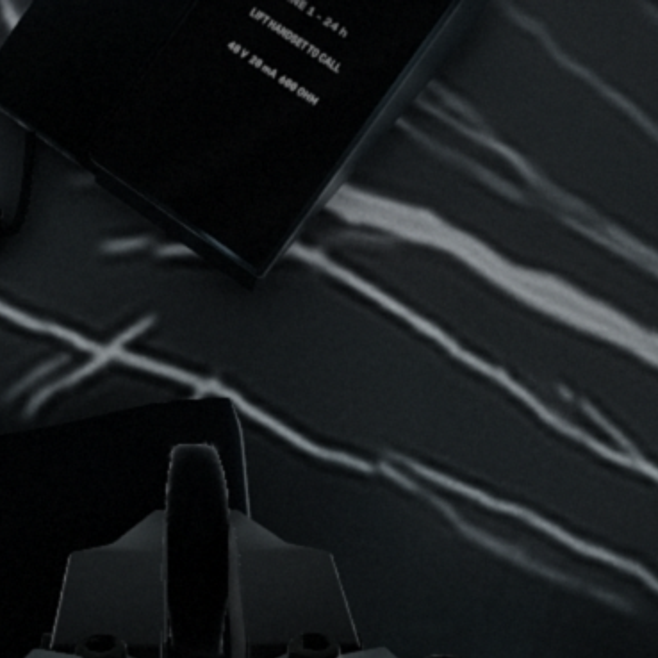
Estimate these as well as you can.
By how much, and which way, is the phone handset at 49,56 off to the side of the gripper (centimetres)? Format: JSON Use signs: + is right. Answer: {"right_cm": -4.5}
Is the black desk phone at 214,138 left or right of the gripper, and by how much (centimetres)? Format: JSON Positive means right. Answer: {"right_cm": 0.9}
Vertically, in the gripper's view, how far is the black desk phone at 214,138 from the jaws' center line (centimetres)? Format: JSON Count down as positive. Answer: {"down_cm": -5.3}
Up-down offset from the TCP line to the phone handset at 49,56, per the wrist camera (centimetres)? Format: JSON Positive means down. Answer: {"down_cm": -7.9}
